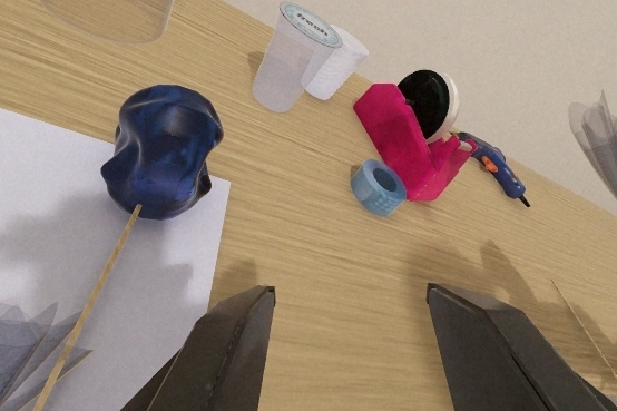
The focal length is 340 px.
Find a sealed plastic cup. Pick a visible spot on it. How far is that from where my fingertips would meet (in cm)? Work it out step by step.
Where the fingertips would meet: at (355, 291), depth ≈ 9.1 cm
Sealed plastic cup: at (300, 55), depth ≈ 32.3 cm
Ahead = object depth - fingertip depth = 32.3 - 9.1 = 23.2 cm
Right of the fingertips ≈ -3.9 cm
Down from the fingertips ≈ -13.9 cm
Straight-line distance = √(ahead² + right² + down²) = √(23.2² + (-3.9)² + (-13.9)²) = 27.3 cm
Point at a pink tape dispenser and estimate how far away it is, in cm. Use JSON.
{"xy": [418, 179], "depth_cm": 38.9}
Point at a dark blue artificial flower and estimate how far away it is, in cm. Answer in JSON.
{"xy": [159, 124], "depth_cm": 18.3}
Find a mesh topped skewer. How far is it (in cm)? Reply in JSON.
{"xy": [614, 152], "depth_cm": 21.3}
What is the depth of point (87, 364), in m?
0.152
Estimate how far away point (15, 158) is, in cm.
19.4
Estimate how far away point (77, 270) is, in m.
0.174
